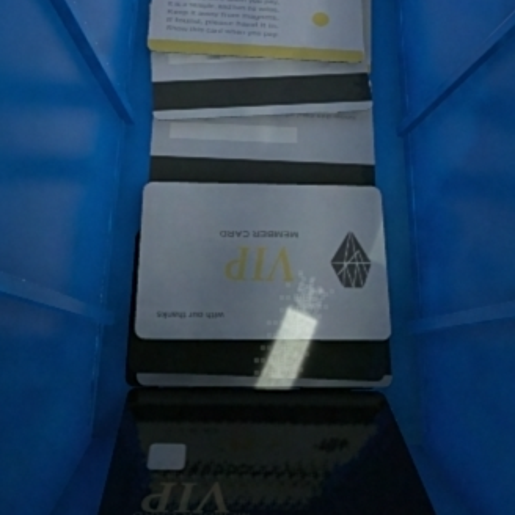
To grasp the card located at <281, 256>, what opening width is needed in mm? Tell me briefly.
Somewhere near 54mm.
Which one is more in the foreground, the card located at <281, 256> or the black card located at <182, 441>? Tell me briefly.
The black card is nearer the lens.
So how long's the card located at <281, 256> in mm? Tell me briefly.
85mm, roughly.
